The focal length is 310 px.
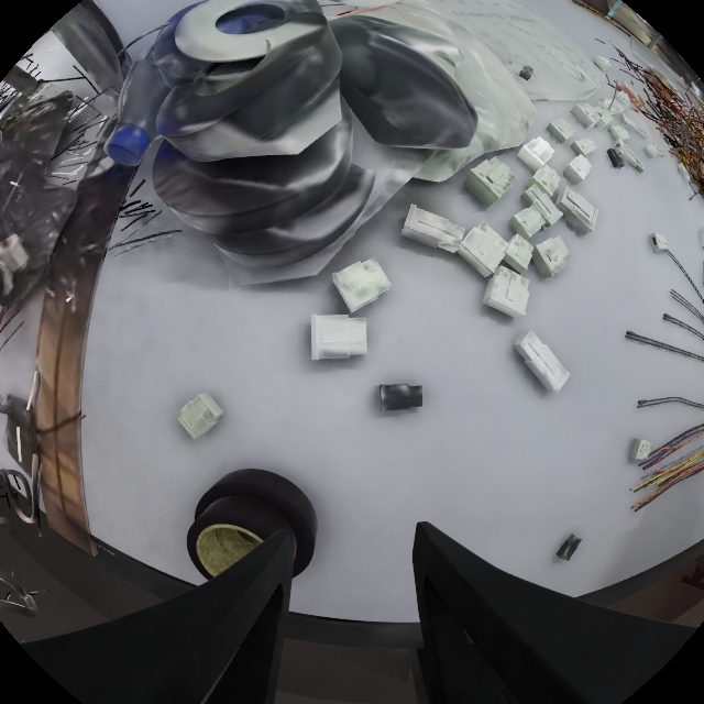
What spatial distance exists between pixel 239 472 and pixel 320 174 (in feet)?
0.453

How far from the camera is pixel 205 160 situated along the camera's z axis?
0.094m

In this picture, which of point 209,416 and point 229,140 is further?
point 209,416

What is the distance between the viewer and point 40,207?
0.417ft

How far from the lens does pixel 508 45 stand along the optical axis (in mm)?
145

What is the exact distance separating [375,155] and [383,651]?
881 mm

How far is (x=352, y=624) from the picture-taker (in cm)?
14.3

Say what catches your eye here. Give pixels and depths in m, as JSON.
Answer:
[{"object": "clear bag", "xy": [271, 100], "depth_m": 0.075}, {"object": "loose black plug", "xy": [413, 393], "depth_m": 0.136}]

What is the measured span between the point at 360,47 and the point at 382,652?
0.948m

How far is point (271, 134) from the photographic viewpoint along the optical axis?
0.288 ft

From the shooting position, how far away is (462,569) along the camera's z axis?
0.041 metres

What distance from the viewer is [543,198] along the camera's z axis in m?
0.135

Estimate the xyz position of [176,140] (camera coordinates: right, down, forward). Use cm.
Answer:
(-6.5, -7.9, 8.1)

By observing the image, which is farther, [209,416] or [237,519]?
[209,416]

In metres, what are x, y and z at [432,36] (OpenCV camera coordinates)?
(0.044, -0.170, 0.097)

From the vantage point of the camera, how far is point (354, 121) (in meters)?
0.113

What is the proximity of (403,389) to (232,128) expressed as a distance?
127 mm
